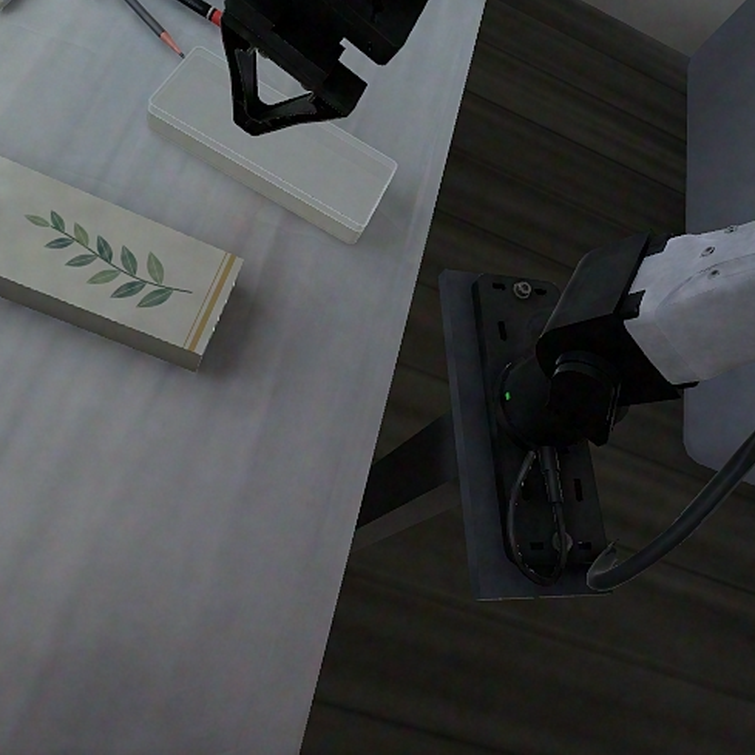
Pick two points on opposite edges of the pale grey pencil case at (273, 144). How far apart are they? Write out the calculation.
Real span ≈ 16.6 cm
Opposite edges: (163, 81), (378, 204)
Apparent span = √((378 - 163)² + (204 - 81)²) = 248 px
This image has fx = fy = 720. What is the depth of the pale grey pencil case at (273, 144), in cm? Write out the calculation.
Distance from the camera = focal length × real span / apparent span = 720 × 16.6 / 248 = 48.2 cm
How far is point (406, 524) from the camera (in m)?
0.699
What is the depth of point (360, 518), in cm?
70.3
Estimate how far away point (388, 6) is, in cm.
28.3
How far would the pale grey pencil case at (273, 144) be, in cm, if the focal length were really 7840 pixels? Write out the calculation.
Distance from the camera = focal length × real span / apparent span = 7840 × 16.6 / 248 = 524.8 cm
